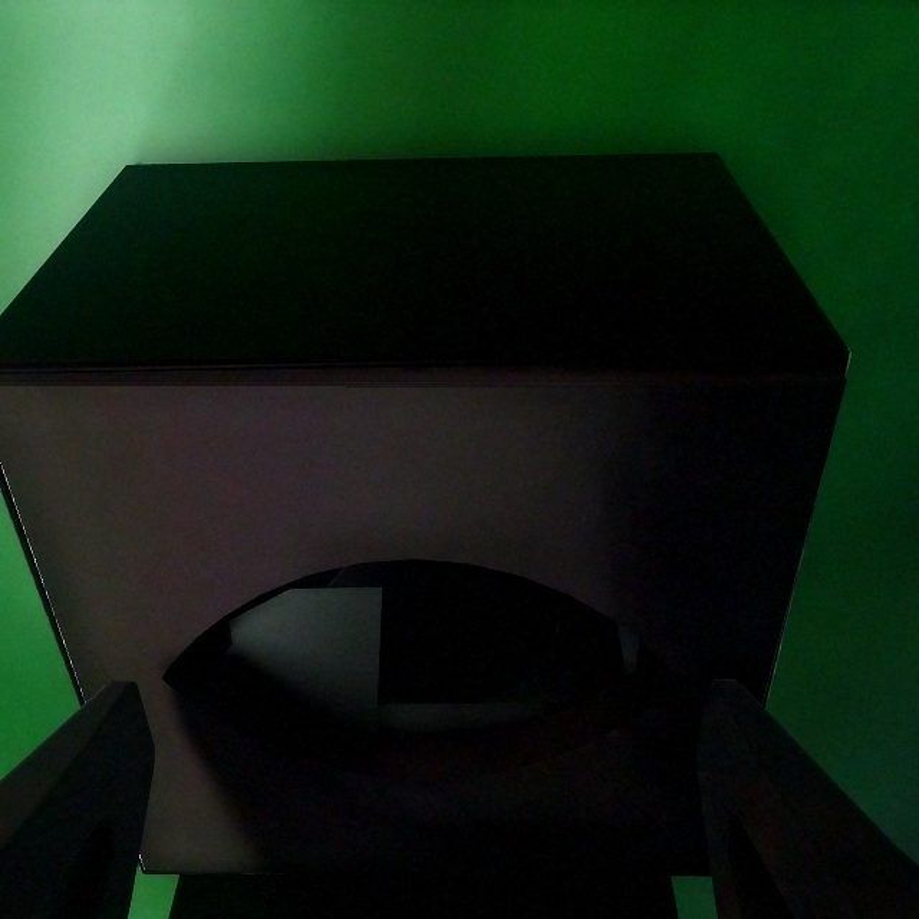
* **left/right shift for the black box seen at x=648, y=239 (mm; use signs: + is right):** 28
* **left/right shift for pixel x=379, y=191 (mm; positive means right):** -7
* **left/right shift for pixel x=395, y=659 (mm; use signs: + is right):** -5
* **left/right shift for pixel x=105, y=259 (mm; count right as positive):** -40
